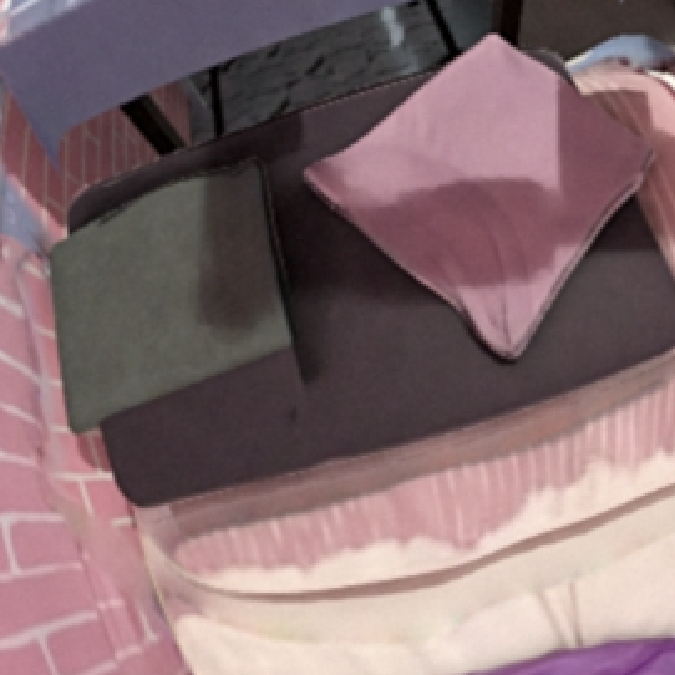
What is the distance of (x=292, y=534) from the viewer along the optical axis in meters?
0.424

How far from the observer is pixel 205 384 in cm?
43.0

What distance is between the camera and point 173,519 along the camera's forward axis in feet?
1.438

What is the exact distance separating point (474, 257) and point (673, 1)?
2.596ft

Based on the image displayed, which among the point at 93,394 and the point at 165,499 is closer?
the point at 165,499

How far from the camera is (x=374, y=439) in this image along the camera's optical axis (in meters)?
0.398

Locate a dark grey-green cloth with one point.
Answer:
(138, 310)

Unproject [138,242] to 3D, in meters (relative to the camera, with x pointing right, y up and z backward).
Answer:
(-0.180, 0.076, -0.469)

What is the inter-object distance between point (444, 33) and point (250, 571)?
3.276 ft

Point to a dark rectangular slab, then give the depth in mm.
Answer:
[222,432], 418 mm

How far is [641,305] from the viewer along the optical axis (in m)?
0.381

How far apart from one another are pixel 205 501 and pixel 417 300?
236mm

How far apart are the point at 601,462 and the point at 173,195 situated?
426 mm

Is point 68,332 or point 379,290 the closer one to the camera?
point 379,290

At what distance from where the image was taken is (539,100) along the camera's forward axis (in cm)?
42.2

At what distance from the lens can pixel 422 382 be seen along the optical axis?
401mm

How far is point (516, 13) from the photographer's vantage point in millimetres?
582

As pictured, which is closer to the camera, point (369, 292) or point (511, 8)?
point (369, 292)

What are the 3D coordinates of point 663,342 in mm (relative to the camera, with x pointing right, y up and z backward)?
(248, -11, -372)
